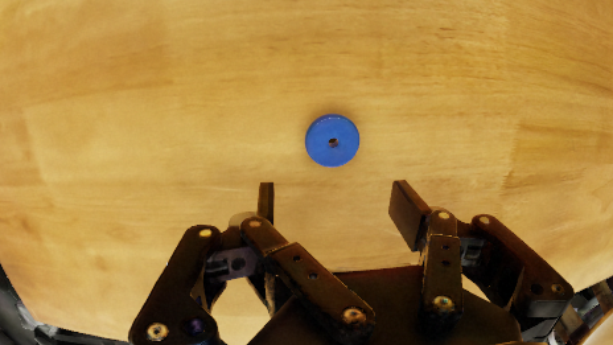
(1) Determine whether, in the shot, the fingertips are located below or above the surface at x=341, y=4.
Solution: Below
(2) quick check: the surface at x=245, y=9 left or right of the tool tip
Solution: left
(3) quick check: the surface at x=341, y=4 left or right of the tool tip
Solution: right
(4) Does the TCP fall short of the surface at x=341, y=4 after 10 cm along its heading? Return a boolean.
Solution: False
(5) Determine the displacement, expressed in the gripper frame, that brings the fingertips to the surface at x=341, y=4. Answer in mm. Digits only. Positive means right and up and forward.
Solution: [13, 105, 59]
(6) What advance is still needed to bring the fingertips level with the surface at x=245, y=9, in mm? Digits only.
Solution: 61
